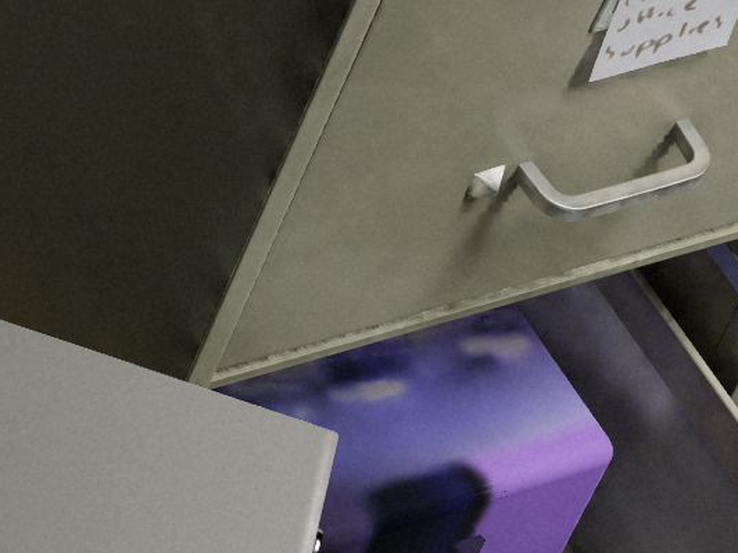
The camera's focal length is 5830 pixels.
> Distance of the paper note at [663, 27] from the lens? (in cm) Digits only.
248
> What is the direct line distance between the paper note at [663, 27] and the point at [688, 83]? (in cm) Digits only.
7
> Depth to the point at [673, 200], please. (in cm) Digits only.
262
> What's the camera's distance to the point at [537, 434]? (in cm) Digits only.
280
> Estimate the real-world distance between the point at [537, 434] and the point at [599, 167]. (in cm) Digits only.
27
> What is the depth value of the point at [606, 246]? (in cm) Digits only.
262
